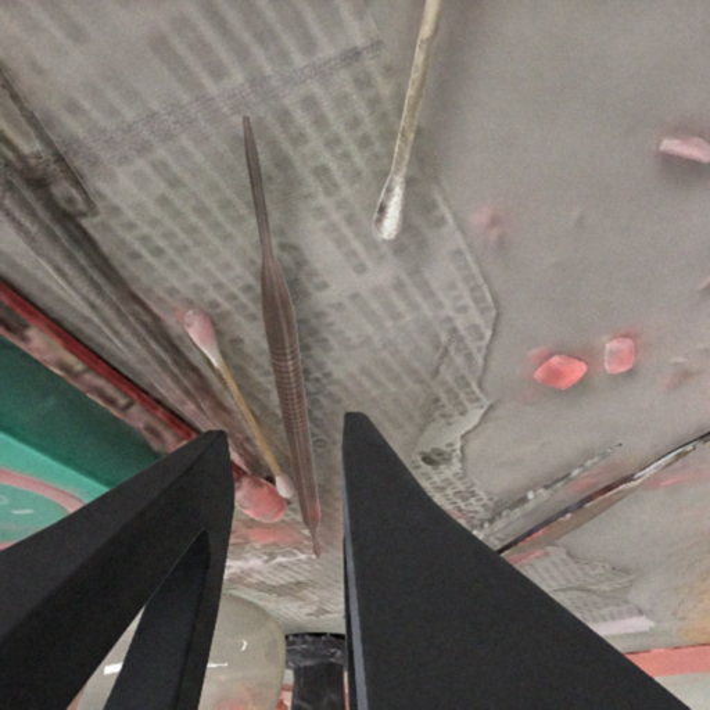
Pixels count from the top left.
distance from camera to the point at (79, 497)? Roughly 121 mm.
The fine carver near (293, 407) and the pencil near (31, 336): distance? Around 53 mm.
What's the range from the camera to the cotton swab near (395, 198)? Maybe 80 mm.
Relative to the camera, is the pink wax shaving near (671, 143) farther off than the fine carver near (293, 407)? no
What's the additional depth of the point at (325, 709) compared with the point at (210, 609)? The point at (325, 709) sits 190 mm further back.
